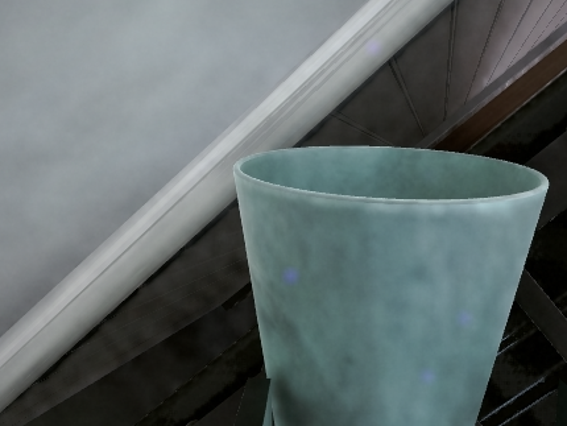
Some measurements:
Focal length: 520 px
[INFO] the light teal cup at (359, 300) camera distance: 4.7 inches.
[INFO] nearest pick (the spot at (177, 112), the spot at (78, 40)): The spot at (78, 40).
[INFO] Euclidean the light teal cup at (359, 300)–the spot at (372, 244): 0.6 inches.
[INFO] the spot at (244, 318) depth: 44.1 inches.
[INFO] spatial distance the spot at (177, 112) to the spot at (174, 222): 3.2 inches.
